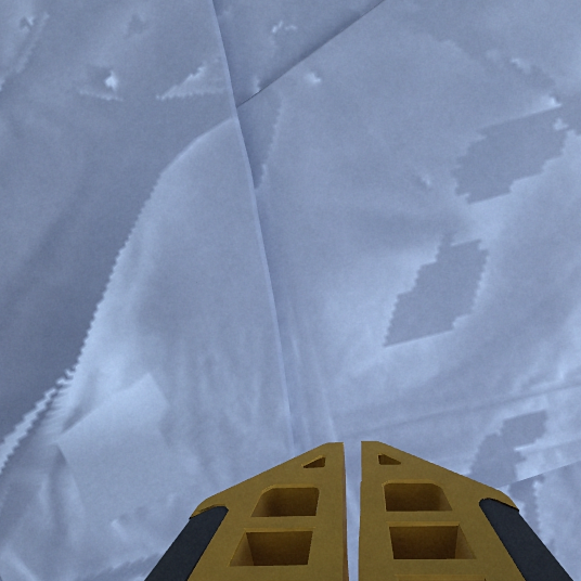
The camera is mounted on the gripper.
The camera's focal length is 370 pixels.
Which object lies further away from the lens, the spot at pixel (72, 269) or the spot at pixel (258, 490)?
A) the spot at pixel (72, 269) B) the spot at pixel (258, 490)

A

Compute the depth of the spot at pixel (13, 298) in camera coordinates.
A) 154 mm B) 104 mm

A

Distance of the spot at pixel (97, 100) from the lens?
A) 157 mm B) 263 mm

A

